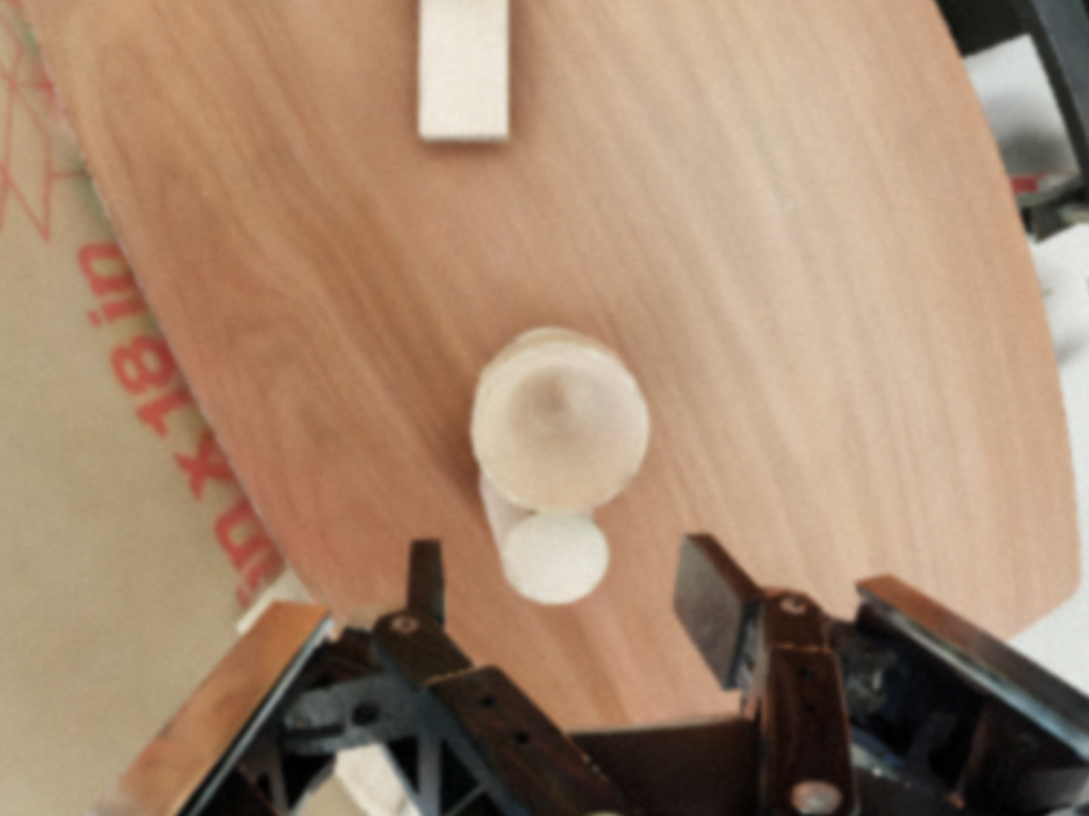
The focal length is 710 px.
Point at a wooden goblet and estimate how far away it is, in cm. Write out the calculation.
Pixel: (535, 390)
Edges: (559, 328), (559, 513)
Apparent size = 513 − 328 = 185 px
True size ≈ 5.0 cm
Distance from the camera = focal length × true size / apparent size = 710 × 5.0 / 185 = 19.2 cm
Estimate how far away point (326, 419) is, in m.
0.263
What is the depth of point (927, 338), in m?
0.232
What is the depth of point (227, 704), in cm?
8.5
